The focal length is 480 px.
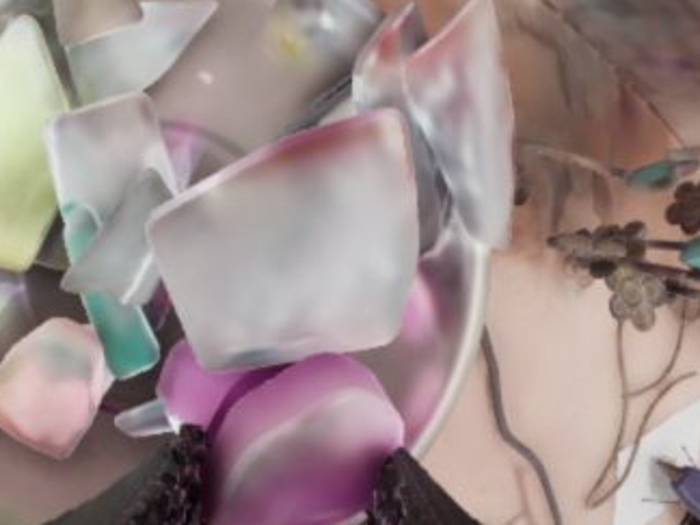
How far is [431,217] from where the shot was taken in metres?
0.113

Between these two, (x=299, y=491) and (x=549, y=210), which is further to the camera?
(x=549, y=210)

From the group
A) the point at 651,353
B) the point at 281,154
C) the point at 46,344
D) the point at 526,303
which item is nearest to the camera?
the point at 281,154

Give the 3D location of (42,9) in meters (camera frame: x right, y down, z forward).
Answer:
(-0.074, -0.063, 0.088)

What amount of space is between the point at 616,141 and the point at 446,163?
154mm

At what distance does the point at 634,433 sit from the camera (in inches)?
8.80

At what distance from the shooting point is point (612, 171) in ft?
0.401

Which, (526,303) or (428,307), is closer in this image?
(428,307)

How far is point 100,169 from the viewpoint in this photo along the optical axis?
8.9 cm

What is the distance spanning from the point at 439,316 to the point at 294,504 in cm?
6.1

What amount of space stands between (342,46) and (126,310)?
8.2 cm

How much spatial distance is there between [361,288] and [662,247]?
0.389ft

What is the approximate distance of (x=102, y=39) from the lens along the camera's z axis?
90mm

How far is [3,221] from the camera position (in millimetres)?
94

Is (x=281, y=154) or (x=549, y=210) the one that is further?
(x=549, y=210)

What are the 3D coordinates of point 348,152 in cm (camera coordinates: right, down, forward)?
(0.0, -1.5, 6.2)

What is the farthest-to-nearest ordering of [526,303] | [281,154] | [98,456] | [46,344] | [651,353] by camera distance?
[651,353], [526,303], [98,456], [46,344], [281,154]

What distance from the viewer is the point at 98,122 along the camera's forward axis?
0.084 meters

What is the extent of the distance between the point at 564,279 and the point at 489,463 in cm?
8.6

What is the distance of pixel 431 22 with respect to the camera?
168 mm

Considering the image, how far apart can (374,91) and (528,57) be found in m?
0.125

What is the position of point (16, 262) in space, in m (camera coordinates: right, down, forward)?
(-0.088, -0.001, 0.105)

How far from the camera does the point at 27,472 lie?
10.1 centimetres
